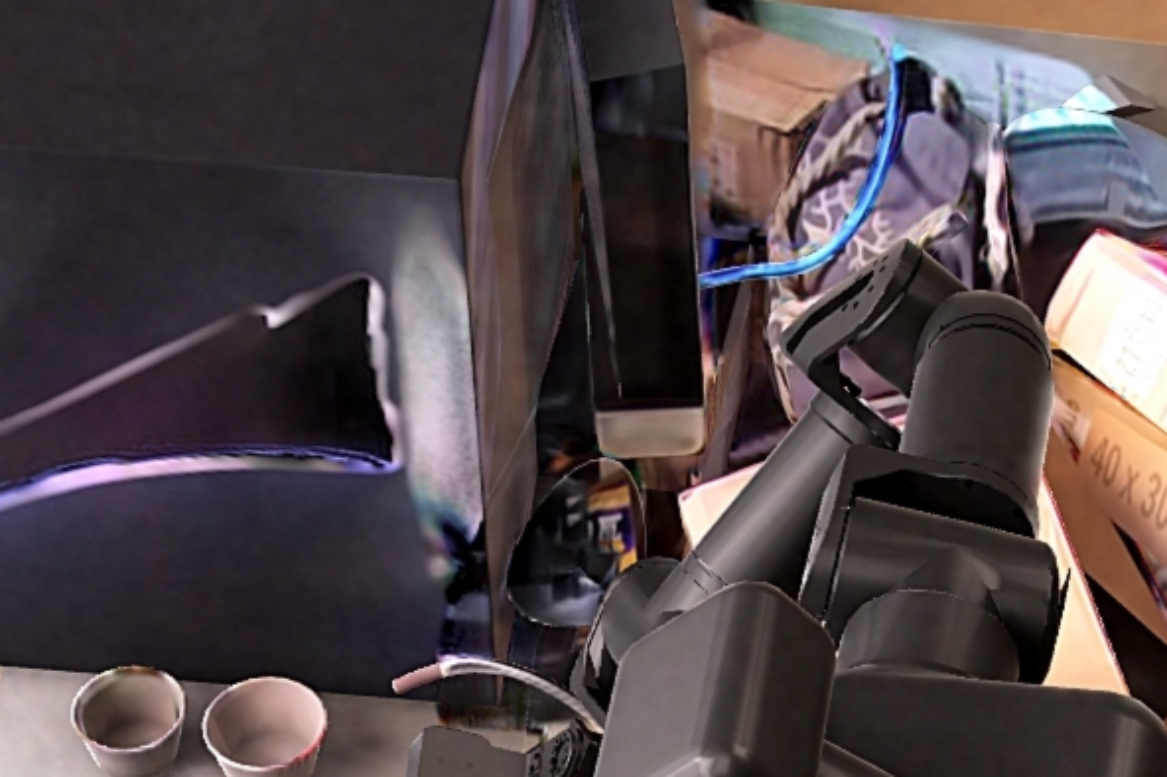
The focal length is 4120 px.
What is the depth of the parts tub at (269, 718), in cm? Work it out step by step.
Real span: about 8.9 cm
Edge pixels: (205, 716), (317, 752)
Span in the image = sqrt((317 - 205)^2 + (752 - 716)^2) = 118 px
Depth = focal length * real span / span in the image = 4120 * 8.9 / 118 = 310.7 cm
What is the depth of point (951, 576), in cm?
224.3
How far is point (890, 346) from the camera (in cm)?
251.3
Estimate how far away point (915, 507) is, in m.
2.32
